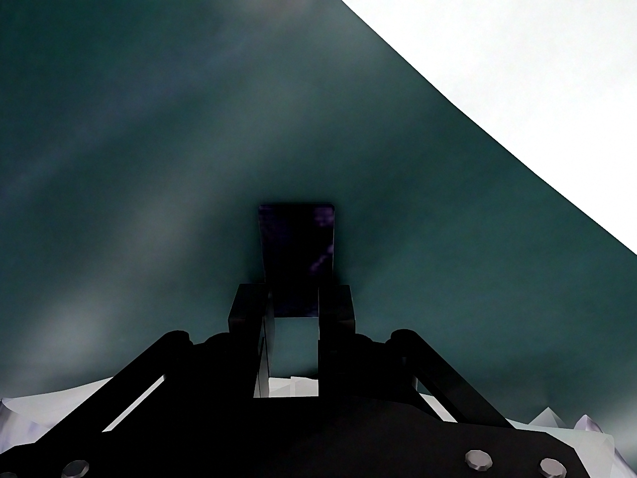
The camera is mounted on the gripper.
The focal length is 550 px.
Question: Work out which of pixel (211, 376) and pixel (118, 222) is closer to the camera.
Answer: Pixel (211, 376).

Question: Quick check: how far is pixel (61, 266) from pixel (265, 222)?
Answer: 5.6cm.

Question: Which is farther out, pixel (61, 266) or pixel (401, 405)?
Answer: Pixel (61, 266).

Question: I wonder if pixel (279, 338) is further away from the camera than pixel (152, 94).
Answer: Yes.

